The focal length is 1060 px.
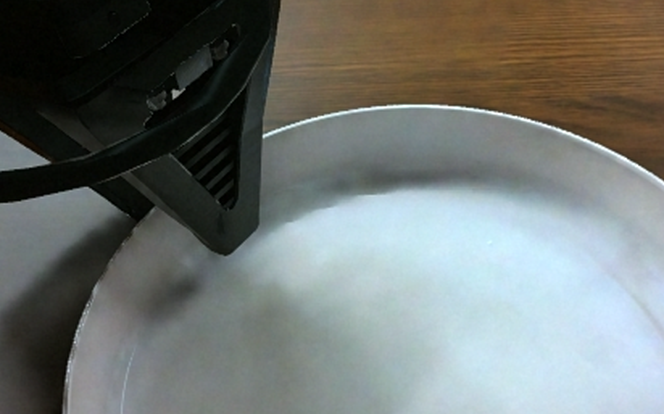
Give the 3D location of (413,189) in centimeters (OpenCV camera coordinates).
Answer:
(2.5, -0.5, 32.4)

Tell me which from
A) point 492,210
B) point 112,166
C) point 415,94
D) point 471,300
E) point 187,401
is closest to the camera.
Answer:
point 112,166

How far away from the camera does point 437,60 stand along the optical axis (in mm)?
365

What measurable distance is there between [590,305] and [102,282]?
0.135m

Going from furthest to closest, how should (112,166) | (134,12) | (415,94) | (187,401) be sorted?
(415,94), (187,401), (134,12), (112,166)

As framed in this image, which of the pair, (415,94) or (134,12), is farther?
(415,94)

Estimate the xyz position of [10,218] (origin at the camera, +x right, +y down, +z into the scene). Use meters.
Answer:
(-0.098, 0.003, 0.321)

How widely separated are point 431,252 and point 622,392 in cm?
6.7

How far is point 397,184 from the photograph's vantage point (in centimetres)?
32.5

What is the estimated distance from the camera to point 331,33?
1.226 ft

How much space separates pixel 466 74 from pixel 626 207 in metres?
0.079

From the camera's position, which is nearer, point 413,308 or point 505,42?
point 413,308

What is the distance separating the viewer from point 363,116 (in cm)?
31.8

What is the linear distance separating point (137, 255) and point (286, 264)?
0.043 m

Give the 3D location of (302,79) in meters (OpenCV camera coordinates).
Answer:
(-0.010, -0.043, 0.359)

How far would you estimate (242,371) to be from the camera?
283 millimetres

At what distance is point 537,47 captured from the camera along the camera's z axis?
37.0 cm

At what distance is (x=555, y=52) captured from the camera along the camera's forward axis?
36.9cm

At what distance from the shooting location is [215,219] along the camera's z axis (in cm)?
28.1

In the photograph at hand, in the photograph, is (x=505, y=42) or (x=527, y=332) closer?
(x=527, y=332)

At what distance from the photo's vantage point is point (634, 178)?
1.002 ft

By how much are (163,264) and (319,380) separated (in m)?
0.056

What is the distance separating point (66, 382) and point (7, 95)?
0.075 metres
